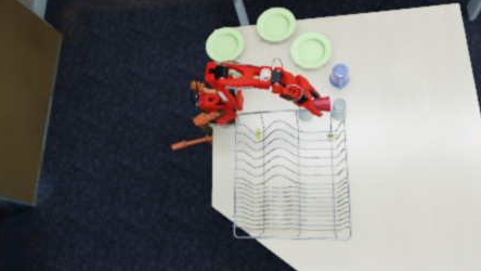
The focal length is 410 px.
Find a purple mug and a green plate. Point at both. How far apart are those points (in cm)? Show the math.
Purple mug: at (340, 81), depth ≈ 120.1 cm
Green plate: at (272, 30), depth ≈ 134.6 cm
Gap across the image ≈ 26.4 cm
Depth gap = 134.6 - 120.1 = 14.5 cm
Total distance = √(gap across the image² + depth gap²) = √(26.4² + 14.5²) = 30.1 cm
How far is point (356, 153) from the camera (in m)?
1.180
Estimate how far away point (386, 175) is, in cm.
114.8
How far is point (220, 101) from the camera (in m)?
1.188
